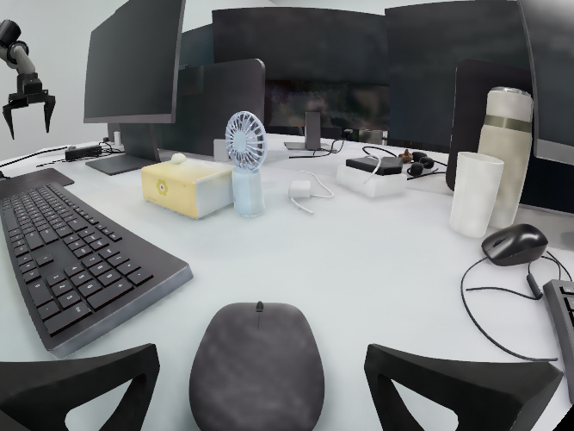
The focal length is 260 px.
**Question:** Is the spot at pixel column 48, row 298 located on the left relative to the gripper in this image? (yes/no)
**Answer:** yes

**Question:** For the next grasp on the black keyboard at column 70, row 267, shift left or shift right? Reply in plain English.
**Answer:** Left!

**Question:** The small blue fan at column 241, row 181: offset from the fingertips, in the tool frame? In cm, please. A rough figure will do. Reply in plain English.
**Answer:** The TCP reaches the small blue fan at column 241, row 181 after a tool-frame translation of 3 cm to the left, 8 cm up and 24 cm forward.

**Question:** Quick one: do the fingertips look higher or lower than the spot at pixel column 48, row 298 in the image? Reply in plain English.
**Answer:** In the image, the fingertips appear lower than the spot at pixel column 48, row 298.

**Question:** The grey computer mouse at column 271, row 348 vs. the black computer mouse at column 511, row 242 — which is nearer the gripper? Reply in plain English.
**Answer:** Go with the grey computer mouse.

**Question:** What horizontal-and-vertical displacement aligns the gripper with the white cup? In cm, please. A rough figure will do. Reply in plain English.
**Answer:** The move is 25 cm to the right and 6 cm up.

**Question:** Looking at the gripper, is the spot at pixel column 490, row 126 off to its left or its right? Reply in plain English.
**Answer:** I'd say right.

